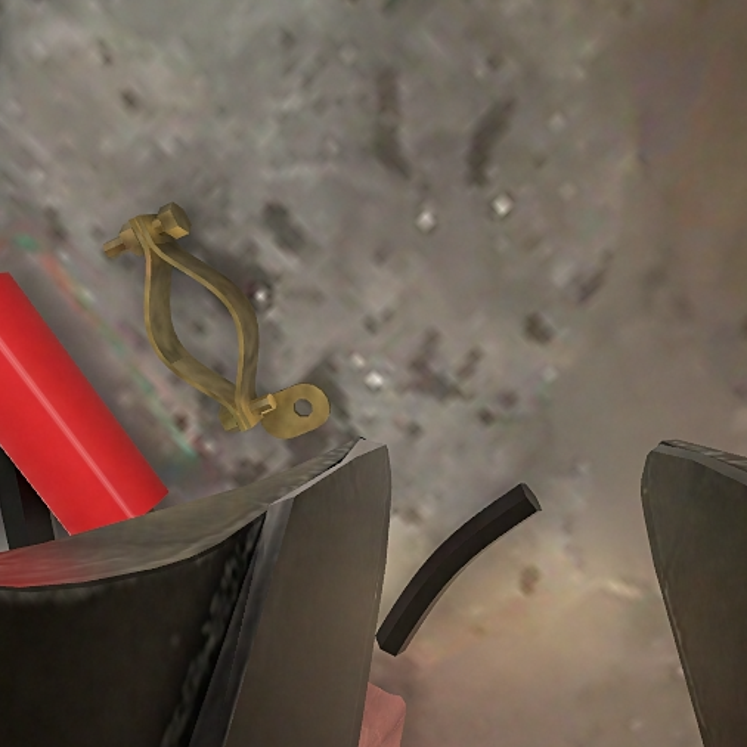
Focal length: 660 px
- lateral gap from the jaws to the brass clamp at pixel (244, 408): left: 2.8 inches
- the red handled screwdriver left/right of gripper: left
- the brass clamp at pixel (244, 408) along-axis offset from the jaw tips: 2.4 inches
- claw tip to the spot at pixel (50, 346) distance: 5.9 inches
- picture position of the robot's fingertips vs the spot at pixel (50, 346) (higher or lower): lower
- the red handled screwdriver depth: 6.9 inches
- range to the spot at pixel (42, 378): 7.0 inches
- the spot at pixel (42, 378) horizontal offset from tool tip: left: 4.8 inches
